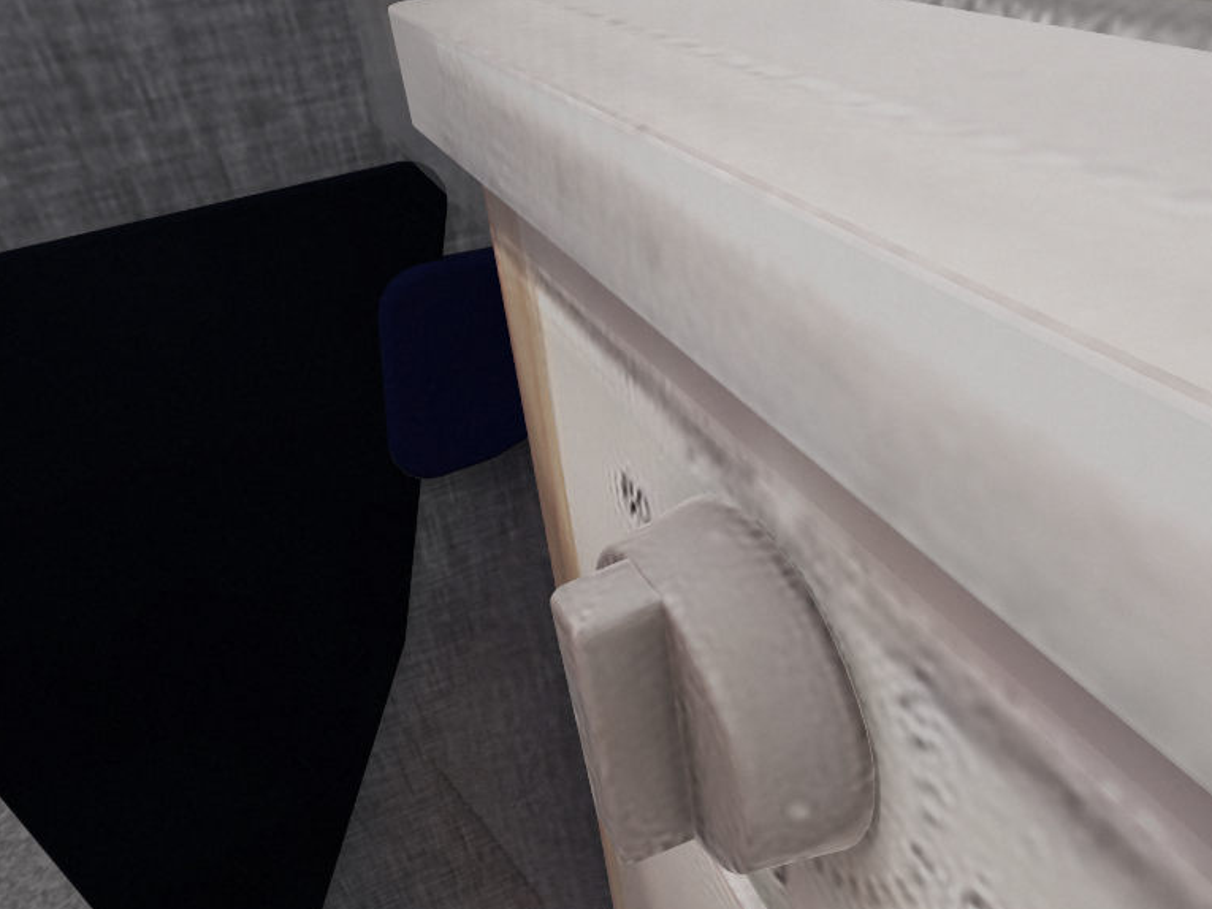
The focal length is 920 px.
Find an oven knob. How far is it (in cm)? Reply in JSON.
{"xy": [666, 665], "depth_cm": 9.5}
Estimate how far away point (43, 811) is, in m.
0.291
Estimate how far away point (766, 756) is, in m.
0.086
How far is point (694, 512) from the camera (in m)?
0.101
